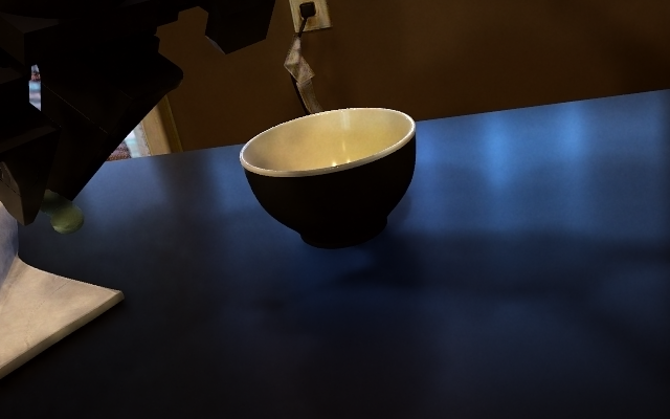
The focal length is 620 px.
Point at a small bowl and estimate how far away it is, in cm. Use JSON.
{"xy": [353, 190], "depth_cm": 34.8}
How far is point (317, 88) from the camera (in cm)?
121.1
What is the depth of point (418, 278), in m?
0.346
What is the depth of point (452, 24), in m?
1.125
